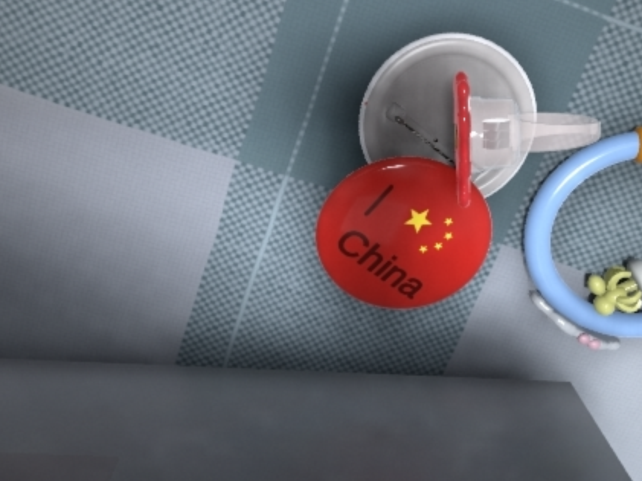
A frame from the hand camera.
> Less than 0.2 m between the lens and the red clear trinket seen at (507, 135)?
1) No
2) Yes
2)
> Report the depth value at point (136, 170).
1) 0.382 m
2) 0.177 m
2)
